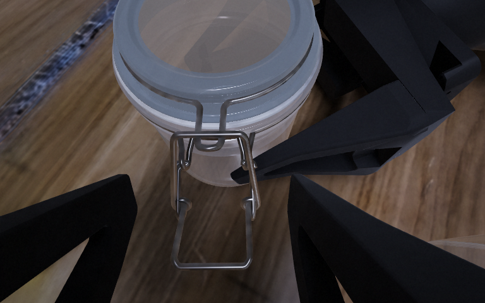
The gap from the gripper tips to the clear container @ x=184, y=68 is around 38 mm.
Looking through the wrist camera, the vertical separation between the gripper's forward line and pixel x=415, y=53 is 33 mm up.
With the gripper as reference, pixel x=415, y=53 sits to the right.
